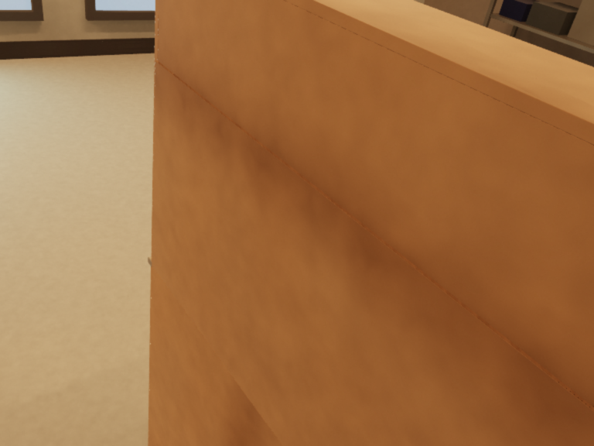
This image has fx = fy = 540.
[INFO] the surface at <356, 90> z distance from camera: 37.7 centimeters
[INFO] closer to camera (the surface at <268, 412> vs the surface at <304, 361>): the surface at <304, 361>
[INFO] how much farther the surface at <206, 379> is than the surface at <466, 145>: 39.7 centimeters
[INFO] the surface at <493, 48> distance from viewpoint: 35.5 centimeters
[INFO] the surface at <124, 250> camera depth: 188.1 centimeters
